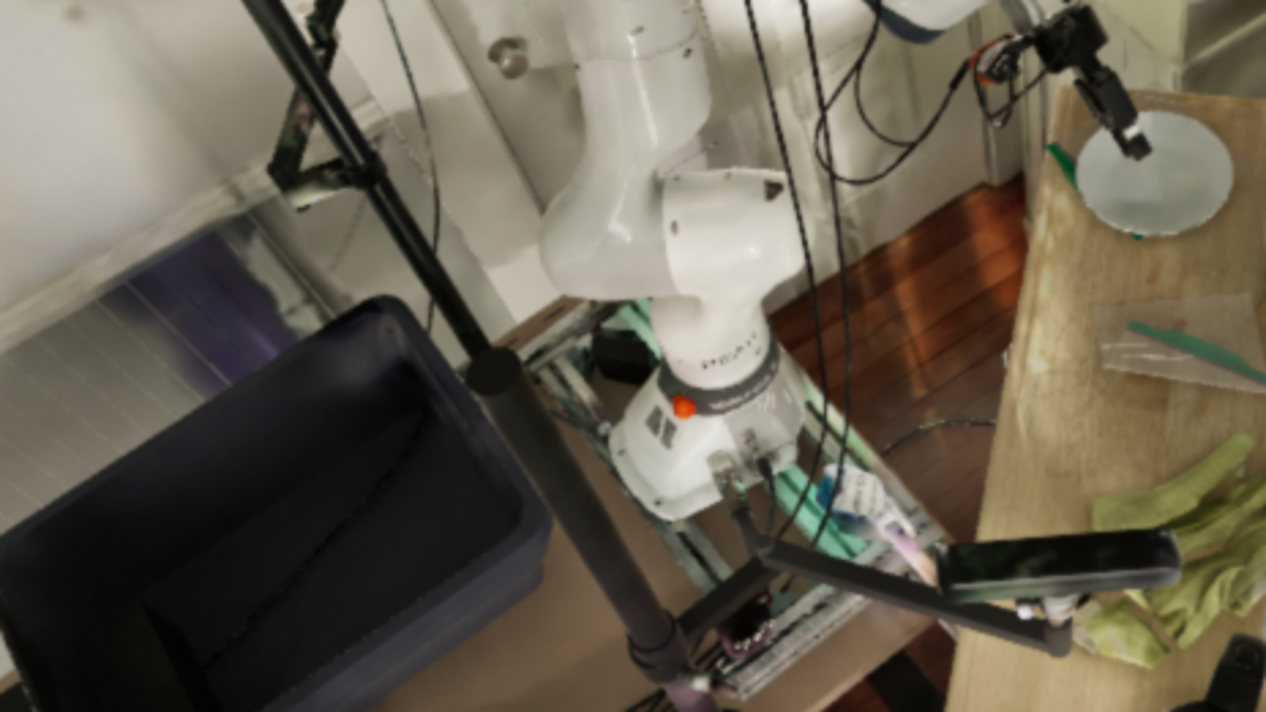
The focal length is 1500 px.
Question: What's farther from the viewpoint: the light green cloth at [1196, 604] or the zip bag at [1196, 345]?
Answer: zip bag

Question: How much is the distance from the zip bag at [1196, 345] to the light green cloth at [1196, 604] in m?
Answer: 0.3

